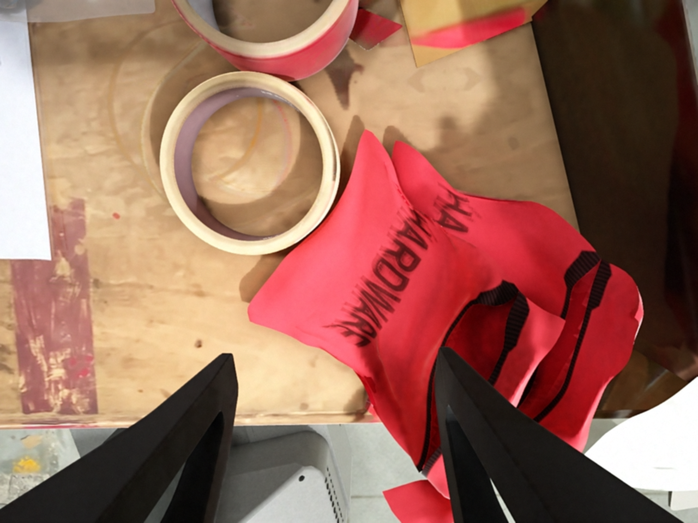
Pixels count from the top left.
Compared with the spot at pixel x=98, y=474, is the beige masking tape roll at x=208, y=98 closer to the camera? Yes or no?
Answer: No.
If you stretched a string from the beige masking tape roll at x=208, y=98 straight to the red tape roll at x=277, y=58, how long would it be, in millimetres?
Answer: Approximately 50 mm.
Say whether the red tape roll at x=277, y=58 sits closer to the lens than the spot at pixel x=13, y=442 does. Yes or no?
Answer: Yes.
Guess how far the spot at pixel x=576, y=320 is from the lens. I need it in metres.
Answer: Approximately 0.200 m.
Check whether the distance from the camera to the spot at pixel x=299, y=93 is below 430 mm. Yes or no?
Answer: Yes.
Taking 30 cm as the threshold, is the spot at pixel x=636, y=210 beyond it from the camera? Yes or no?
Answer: No.
